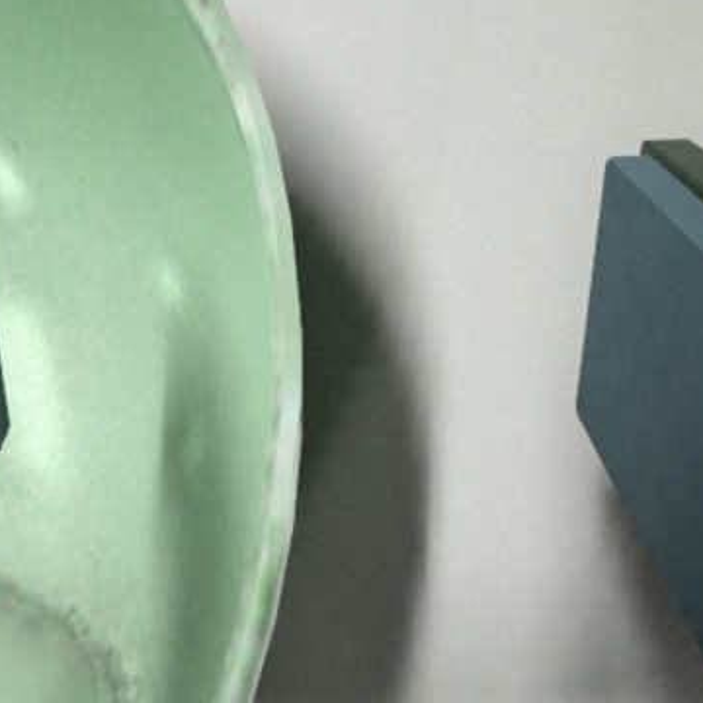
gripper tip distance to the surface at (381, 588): 6.5cm
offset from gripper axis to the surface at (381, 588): Right by 1.5cm / down by 5.5cm
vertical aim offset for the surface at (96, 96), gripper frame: Up by 0.3cm
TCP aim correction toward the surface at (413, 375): Right by 1.9cm / down by 3.3cm
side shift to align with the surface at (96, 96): Left by 2.3cm
